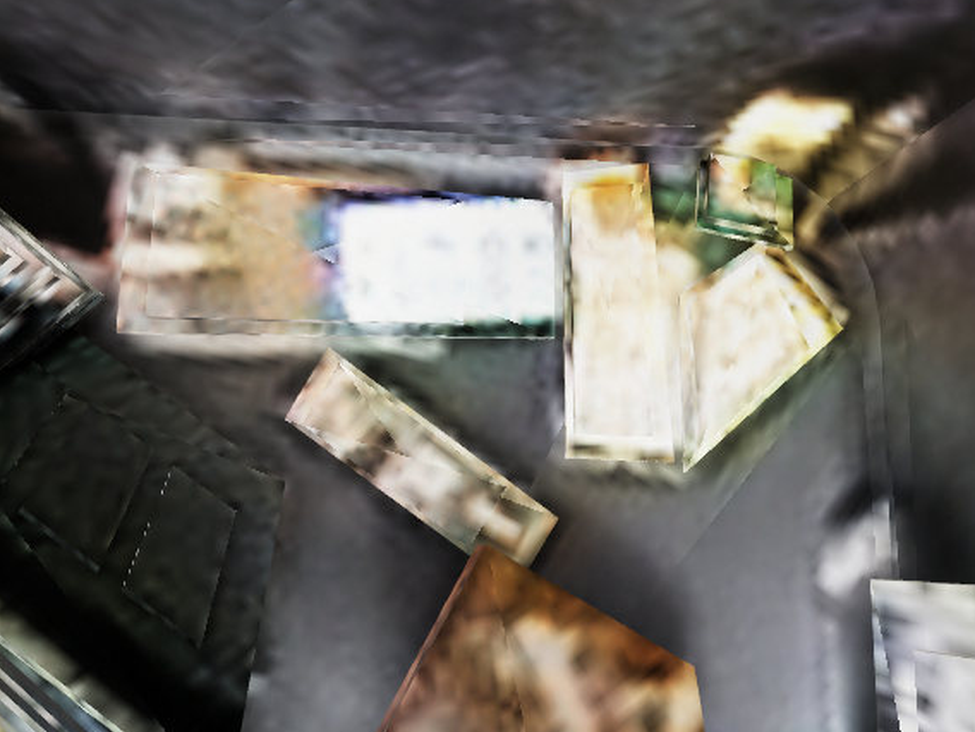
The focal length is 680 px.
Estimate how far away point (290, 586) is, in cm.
10.5
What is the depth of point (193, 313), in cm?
10.4
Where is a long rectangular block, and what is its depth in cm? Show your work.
Pixel: (213, 227)
Edge pixels: (123, 247), (554, 262)
Size in the image = sqrt((554 - 123)**2 + (262 - 247)**2) = 431 px
Actual size ~ 6.8 cm
Depth = focal length * actual size / size in the image = 680 * 6.8 / 431 = 10.7 cm
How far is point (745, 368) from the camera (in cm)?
11.4
